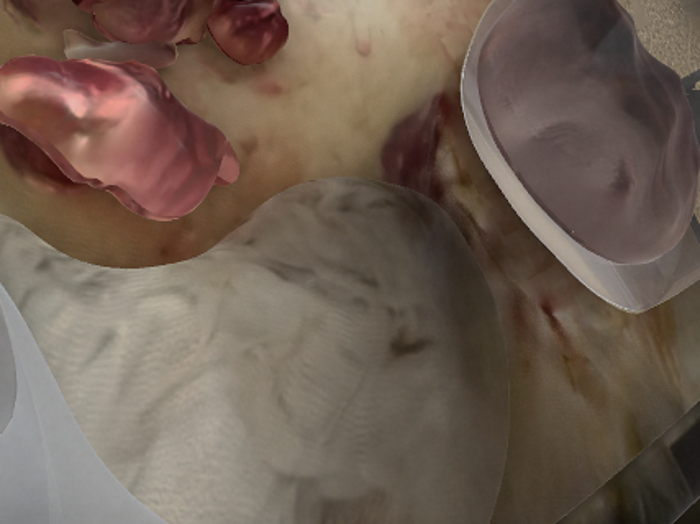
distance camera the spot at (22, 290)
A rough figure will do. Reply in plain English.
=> Estimated at 13 inches.
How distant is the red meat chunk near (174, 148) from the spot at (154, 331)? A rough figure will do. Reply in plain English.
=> About 3 inches, straight-line.
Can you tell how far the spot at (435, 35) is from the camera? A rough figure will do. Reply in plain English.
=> Approximately 21 inches.
